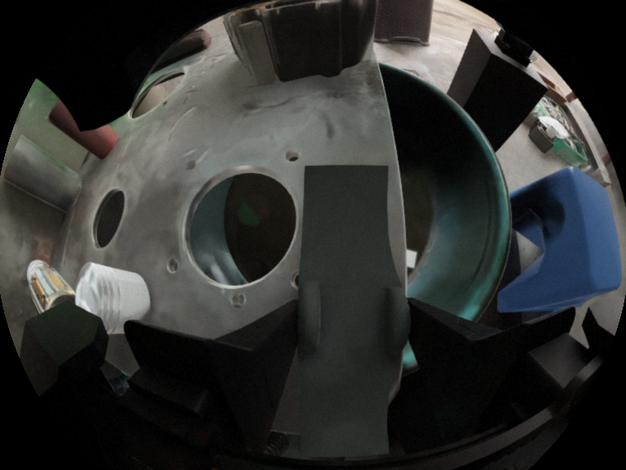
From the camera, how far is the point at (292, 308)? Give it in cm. Approximately 9.0 centimetres.
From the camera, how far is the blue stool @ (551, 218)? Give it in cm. Approximately 25.4 centimetres.
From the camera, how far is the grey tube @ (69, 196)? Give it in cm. Approximately 14.6 centimetres.
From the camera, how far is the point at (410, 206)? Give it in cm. Approximately 35.2 centimetres.
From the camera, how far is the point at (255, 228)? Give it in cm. Approximately 36.5 centimetres.
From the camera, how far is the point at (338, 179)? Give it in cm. Approximately 12.7 centimetres.
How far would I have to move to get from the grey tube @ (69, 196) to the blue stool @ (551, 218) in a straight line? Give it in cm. Estimated: 79.0 centimetres.
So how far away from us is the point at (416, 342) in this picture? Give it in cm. Looks like 8.0 centimetres.
